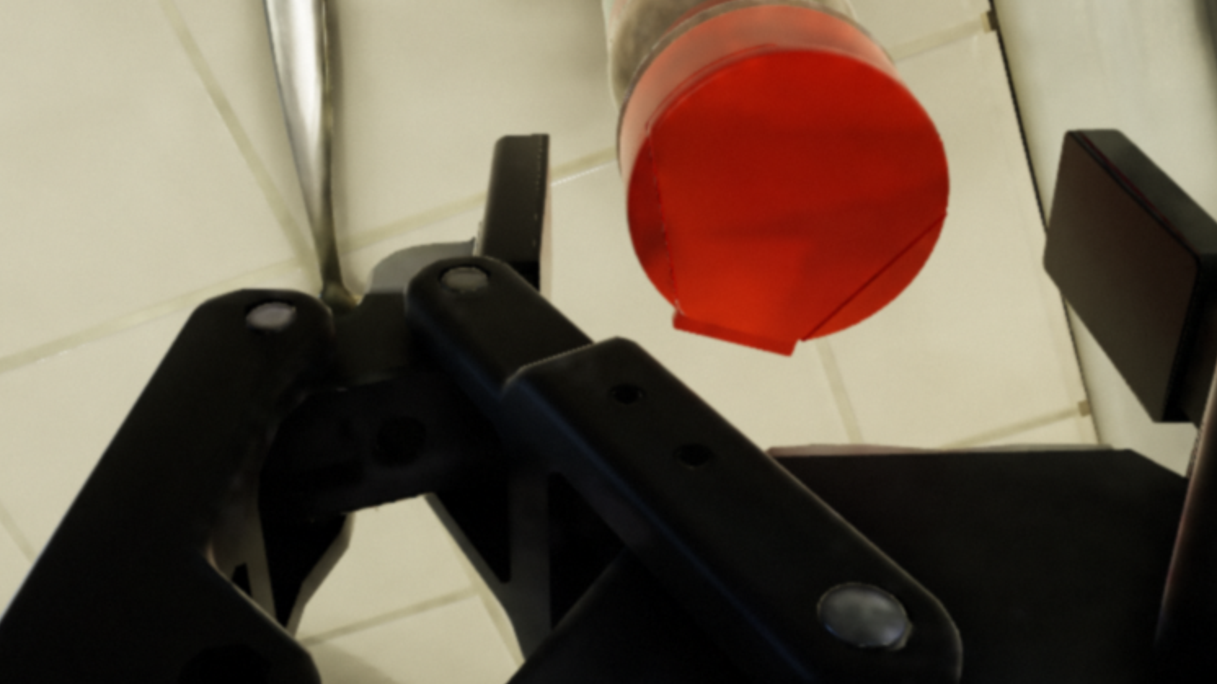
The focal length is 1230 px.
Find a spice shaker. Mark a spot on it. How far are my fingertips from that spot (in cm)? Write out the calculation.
Where the fingertips would meet: at (791, 171), depth: about 17.4 cm
Spice shaker: at (785, 201), depth: about 16.5 cm
Forward = object depth - fingertip depth = 16.5 - 17.4 = -0.9 cm
Right of the fingertips: about -0.2 cm
Down from the fingertips: about 0.4 cm
Total distance = sqrt(forward^2 + right^2 + down^2) = sqrt((-0.9)^2 + (-0.2)^2 + 0.4^2) = 1.0 cm
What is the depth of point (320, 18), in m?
0.267
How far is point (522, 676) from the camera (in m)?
0.082
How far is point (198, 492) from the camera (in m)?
0.094
